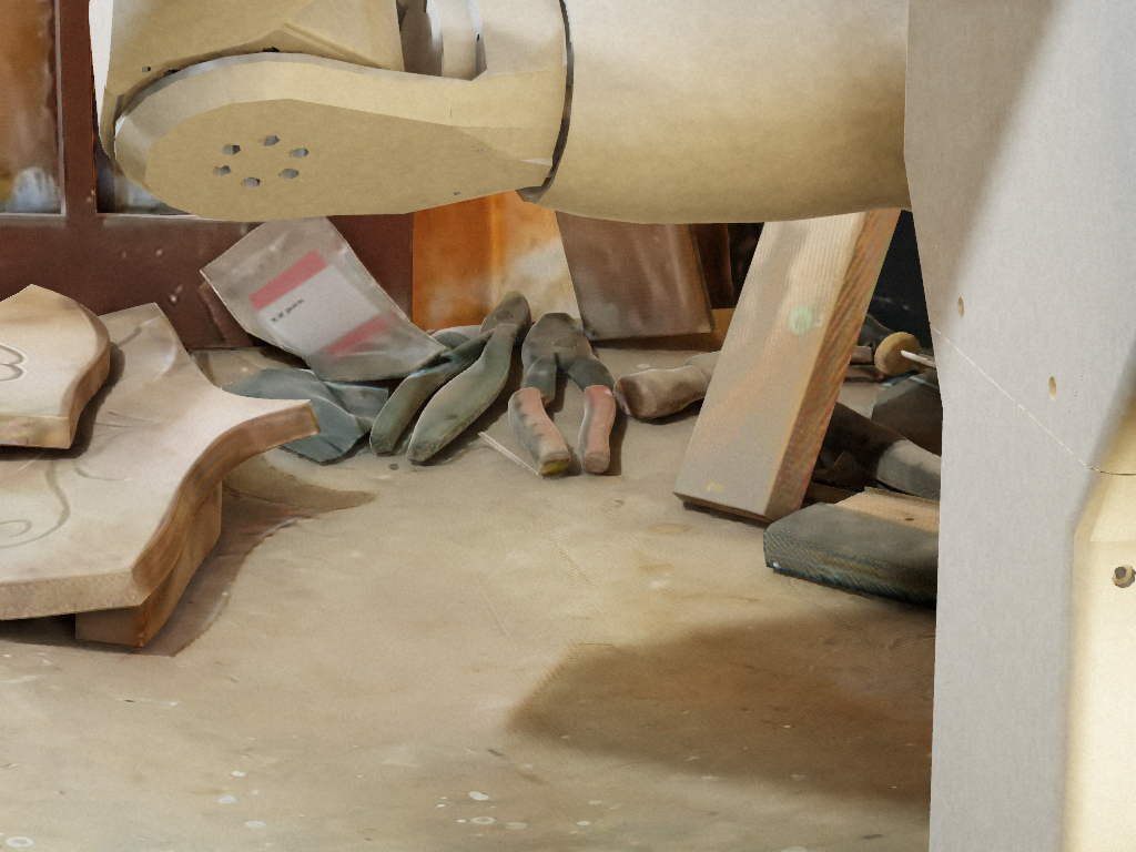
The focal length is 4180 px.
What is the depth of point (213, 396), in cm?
203.3
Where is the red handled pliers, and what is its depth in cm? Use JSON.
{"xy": [555, 355], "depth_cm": 221.7}
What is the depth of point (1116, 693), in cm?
132.3
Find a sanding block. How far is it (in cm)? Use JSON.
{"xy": [809, 541], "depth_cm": 193.8}
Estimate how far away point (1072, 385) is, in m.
1.298
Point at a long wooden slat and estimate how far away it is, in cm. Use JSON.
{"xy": [788, 312], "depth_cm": 203.2}
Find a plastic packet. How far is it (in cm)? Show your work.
Position in the image: (352, 337)
Opposite edges: (248, 232), (382, 379)
Span in pixels = sqrt((382 - 248)**2 + (379 - 232)**2) = 199 px
Actual span ~ 11.0 cm
Distance from the camera = focal length * actual span / span in pixels = 4180 * 11.0 / 199 = 231.1 cm
